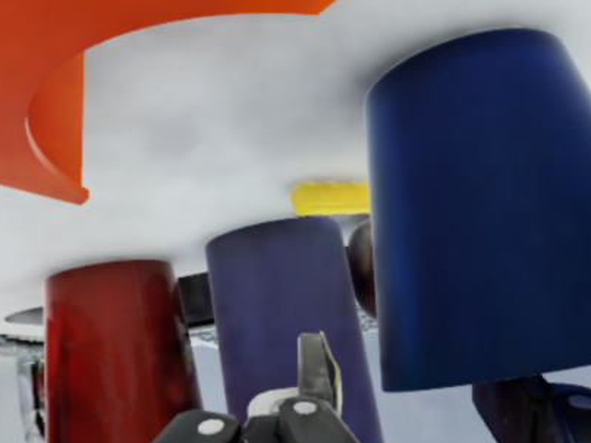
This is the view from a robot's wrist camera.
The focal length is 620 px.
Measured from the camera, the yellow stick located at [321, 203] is 9.6 inches away.
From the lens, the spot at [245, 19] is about 5.0 inches away.
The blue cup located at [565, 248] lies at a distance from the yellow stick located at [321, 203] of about 5.0 inches.
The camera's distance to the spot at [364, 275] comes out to 12.5 inches.
